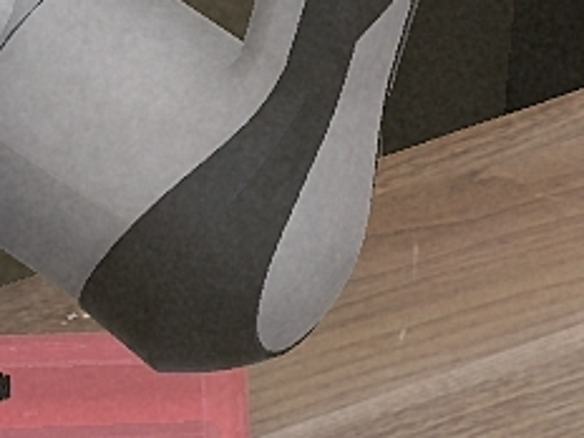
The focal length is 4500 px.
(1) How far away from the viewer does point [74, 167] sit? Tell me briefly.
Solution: Somewhere near 1.36m.
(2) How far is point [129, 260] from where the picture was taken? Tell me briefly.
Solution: 1.36m.
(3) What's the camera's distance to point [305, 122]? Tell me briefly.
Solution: Roughly 1.35m.
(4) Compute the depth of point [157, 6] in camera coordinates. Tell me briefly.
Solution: Approximately 1.39m.
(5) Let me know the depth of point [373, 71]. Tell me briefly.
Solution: Roughly 1.36m from the viewpoint.
